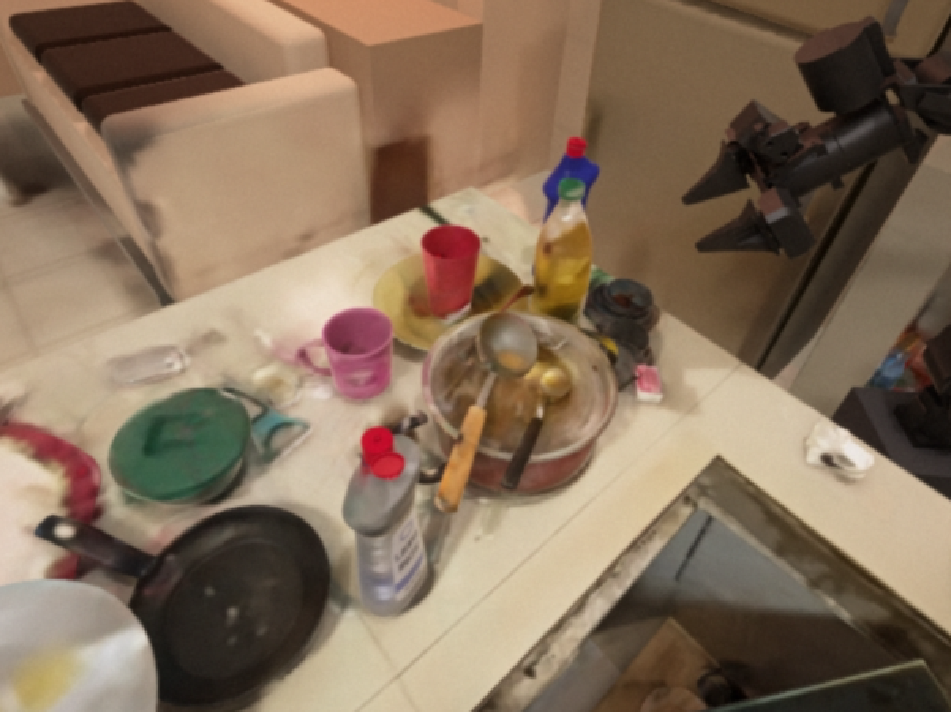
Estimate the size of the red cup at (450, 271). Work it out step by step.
True size ≈ 13.8 cm
Edges: (450, 225), (450, 320)
Size in pixels = 320 - 225 = 95 px
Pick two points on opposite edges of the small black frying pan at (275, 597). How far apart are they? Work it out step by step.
True size ≈ 15.7 cm
Edges: (181, 532), (190, 706)
Size in pixels = √((190 - 181)² + (706 - 532)²) = 174 px
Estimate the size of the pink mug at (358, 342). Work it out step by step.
True size ≈ 10.6 cm
Edges: (333, 382), (379, 311)
Size in pixels = √((379 - 333)² + (382 - 311)²) = 85 px
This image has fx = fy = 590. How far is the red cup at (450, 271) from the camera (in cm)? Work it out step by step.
Distance = focal length · true size / size in pixels = 590 · 13.8 / 95 = 85.7 cm
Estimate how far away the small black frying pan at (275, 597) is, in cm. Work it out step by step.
Distance = focal length · true size / size in pixels = 590 · 15.7 / 174 = 53.2 cm
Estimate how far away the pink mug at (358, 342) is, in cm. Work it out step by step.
Distance = focal length · true size / size in pixels = 590 · 10.6 / 85 = 73.6 cm
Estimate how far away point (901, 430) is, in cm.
79.0
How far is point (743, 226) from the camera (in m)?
0.575
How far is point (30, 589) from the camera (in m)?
0.472
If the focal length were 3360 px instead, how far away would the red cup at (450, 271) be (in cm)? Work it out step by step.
Distance = focal length · true size / size in pixels = 3360 · 13.8 / 95 = 488.1 cm
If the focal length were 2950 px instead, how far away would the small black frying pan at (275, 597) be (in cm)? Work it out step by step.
Distance = focal length · true size / size in pixels = 2950 · 15.7 / 174 = 266.2 cm
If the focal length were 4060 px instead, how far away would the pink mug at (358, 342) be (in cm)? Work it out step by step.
Distance = focal length · true size / size in pixels = 4060 · 10.6 / 85 = 506.3 cm
